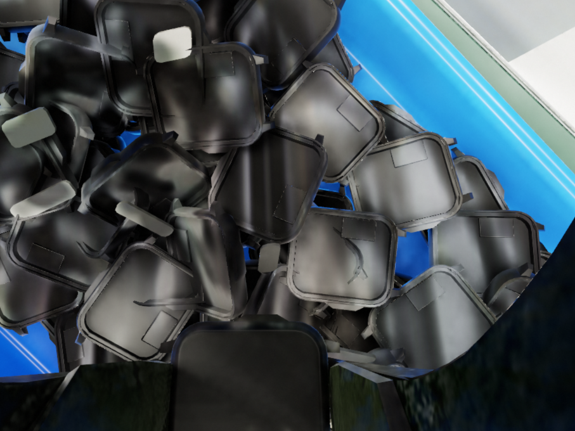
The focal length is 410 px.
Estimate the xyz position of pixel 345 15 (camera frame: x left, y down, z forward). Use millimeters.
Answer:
(-25, -85, 171)

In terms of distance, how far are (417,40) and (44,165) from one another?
0.149 m

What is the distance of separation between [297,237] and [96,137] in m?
0.100

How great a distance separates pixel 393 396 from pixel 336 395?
0.150 feet

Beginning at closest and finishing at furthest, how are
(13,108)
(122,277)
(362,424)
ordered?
1. (362,424)
2. (13,108)
3. (122,277)

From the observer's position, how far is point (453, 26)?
18.4 cm

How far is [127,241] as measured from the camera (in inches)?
6.58

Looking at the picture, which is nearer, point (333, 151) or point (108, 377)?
point (108, 377)

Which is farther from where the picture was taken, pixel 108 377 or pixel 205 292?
pixel 205 292

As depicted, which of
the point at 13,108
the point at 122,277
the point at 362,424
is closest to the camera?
the point at 362,424

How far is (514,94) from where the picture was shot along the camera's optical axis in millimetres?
187

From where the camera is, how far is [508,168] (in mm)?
170

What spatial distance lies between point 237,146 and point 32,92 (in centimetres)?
7.8

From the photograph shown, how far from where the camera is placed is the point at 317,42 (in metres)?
0.155

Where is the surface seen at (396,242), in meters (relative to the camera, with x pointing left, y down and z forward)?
(-0.042, 0.010, 0.159)

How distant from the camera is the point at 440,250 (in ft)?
0.564

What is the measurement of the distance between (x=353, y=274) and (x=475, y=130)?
7.8 centimetres

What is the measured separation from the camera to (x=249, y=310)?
0.150 m

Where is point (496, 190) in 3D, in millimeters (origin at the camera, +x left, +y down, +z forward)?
(-89, -11, 175)

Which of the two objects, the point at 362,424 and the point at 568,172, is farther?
the point at 568,172

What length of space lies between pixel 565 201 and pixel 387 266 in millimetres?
75

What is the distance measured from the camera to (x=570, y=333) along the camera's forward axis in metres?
0.023

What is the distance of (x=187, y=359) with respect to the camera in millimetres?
107
